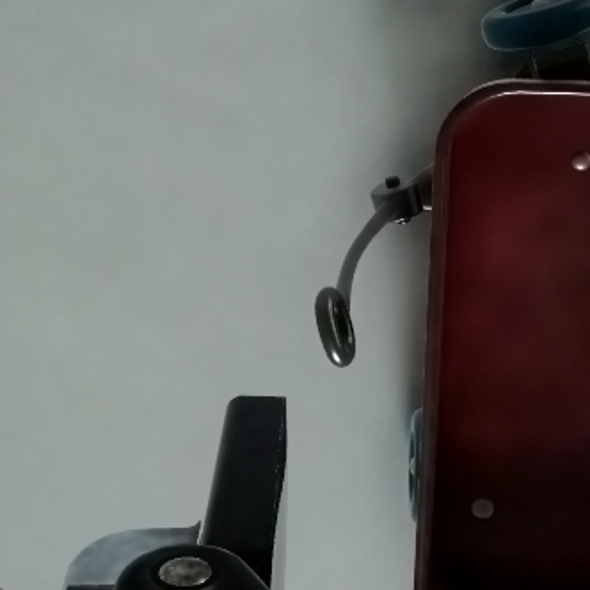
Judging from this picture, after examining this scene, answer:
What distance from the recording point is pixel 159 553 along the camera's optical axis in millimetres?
118

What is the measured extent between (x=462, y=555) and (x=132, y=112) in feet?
0.322

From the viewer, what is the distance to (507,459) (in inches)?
9.26

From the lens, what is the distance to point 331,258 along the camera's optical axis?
251 mm

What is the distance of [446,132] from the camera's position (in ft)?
0.649

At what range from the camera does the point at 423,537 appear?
0.727 ft

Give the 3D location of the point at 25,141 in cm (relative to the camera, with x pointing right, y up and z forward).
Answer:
(-4.9, 2.8, 24.5)

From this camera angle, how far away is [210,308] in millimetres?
255

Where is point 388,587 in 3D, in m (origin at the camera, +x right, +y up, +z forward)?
(0.019, -0.058, 0.274)

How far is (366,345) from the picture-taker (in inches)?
10.10

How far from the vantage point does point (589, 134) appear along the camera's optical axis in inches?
8.45

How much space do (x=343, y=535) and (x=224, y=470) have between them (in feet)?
0.449

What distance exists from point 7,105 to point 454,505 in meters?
0.106

